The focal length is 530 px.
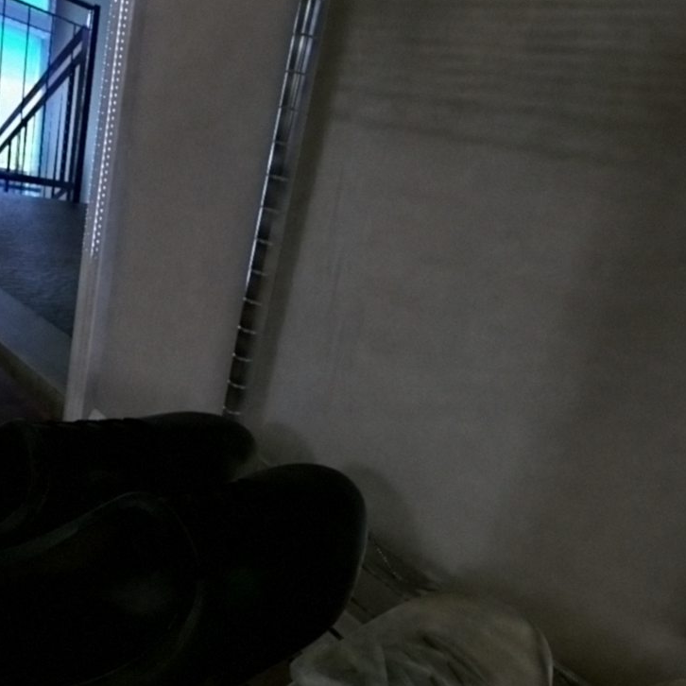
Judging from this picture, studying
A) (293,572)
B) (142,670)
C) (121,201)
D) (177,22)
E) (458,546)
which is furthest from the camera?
(121,201)

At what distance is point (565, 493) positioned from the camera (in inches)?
13.28

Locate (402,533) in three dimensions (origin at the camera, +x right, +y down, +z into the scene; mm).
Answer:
(46, 147, 413)

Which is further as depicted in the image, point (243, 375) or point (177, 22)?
point (177, 22)

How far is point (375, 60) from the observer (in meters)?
0.397

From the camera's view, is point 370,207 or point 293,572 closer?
point 293,572

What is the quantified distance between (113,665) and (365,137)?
363mm

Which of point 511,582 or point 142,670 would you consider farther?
point 511,582

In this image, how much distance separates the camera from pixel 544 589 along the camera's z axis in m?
0.349

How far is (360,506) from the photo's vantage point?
1.138 ft

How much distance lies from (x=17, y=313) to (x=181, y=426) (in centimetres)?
86.1

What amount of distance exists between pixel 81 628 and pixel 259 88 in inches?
16.59

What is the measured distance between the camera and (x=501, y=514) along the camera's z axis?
36.4 cm

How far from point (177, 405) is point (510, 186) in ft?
1.321

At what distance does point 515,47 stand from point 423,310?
17.8 cm

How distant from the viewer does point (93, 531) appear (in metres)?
0.241

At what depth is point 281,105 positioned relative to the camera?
1.317 ft

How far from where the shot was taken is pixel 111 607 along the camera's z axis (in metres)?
0.247

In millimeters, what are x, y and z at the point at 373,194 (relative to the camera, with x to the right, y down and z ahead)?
(23, -114, 406)

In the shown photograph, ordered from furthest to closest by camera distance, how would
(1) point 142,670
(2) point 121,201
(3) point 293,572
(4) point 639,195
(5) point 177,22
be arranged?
1. (2) point 121,201
2. (5) point 177,22
3. (4) point 639,195
4. (3) point 293,572
5. (1) point 142,670

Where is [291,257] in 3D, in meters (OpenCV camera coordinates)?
(-0.044, -0.074, 0.460)

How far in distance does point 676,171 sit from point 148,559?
0.352 meters

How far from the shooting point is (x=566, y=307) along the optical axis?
1.079 ft
